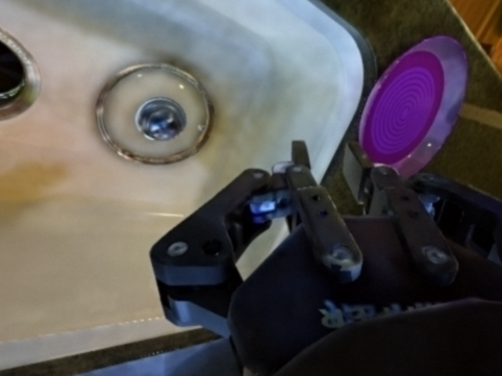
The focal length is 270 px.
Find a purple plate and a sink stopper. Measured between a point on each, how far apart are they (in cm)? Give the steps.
Purple plate: pixel (424, 122), depth: about 38.2 cm
Sink stopper: pixel (152, 128), depth: about 36.4 cm
Offset across the image: about 37.3 cm
Depth offset = 38.2 - 36.4 = 1.8 cm
Total distance = sqrt(offset across the image^2 + depth offset^2) = sqrt(37.3^2 + 1.8^2) = 37.3 cm
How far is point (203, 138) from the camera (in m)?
0.44
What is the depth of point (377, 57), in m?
0.29
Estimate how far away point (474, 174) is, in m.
0.57
